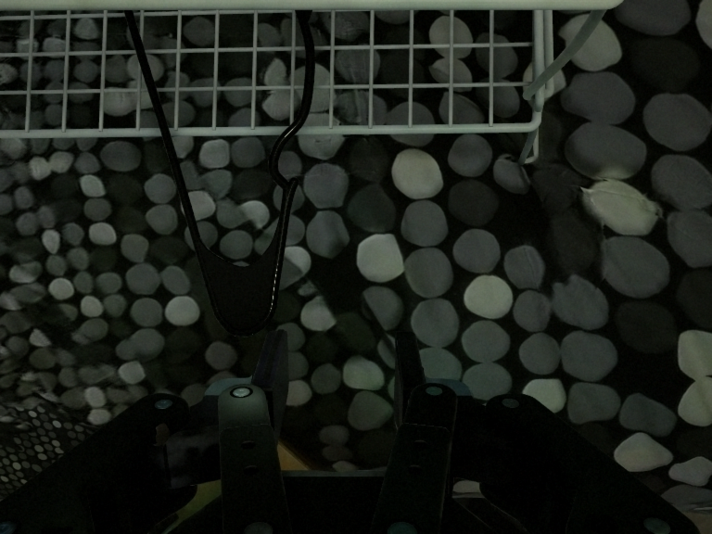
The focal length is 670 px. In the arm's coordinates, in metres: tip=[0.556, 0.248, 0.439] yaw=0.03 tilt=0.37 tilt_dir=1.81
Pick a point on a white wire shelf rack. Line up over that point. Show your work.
White wire shelf rack: at (415, 129)
Going straight down, the gripper lands at: (386, 311)
Offset right in the picture ~ 0.026 m
Offset up in the picture ~ 0.127 m
Picture right, in the arm's axes = (cos(yaw), sin(yaw)) = (cos(0.03), sin(0.03)) = (1.000, 0.030)
Picture up, in the arm's axes = (-sin(yaw), cos(yaw)) = (-0.030, 1.000)
Move = offset right * picture right + offset up * picture up = 0.026 * (1.000, 0.030) + 0.127 * (-0.030, 1.000) = (0.022, 0.128) m
Goal = tip + move = (0.556, 0.248) + (0.022, 0.128) = (0.578, 0.376) m
Distance to move = sqrt(0.022**2 + 0.128**2) = 0.130 m
Lined up already (within 0.02 m)? 0.130 >= 0.02, so no
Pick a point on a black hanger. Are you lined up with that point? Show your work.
Black hanger: at (250, 307)
Going straight down, the gripper lands at: (386, 311)
Offset right in the picture ~ -0.083 m
Offset up in the picture ~ 0.008 m
Picture right, in the arm's axes = (cos(yaw), sin(yaw)) = (cos(0.03), sin(0.03)) = (1.000, 0.030)
Picture up, in the arm's axes = (-sin(yaw), cos(yaw)) = (-0.030, 1.000)
Move = offset right * picture right + offset up * picture up = -0.083 * (1.000, 0.030) + 0.008 * (-0.030, 1.000) = (-0.083, 0.006) m
Goal = tip + move = (0.556, 0.248) + (-0.083, 0.006) = (0.473, 0.254) m
Distance to move = sqrt((-0.083)**2 + 0.006**2) = 0.083 m
Lined up (within 0.02 m)? 0.083 >= 0.02, so no
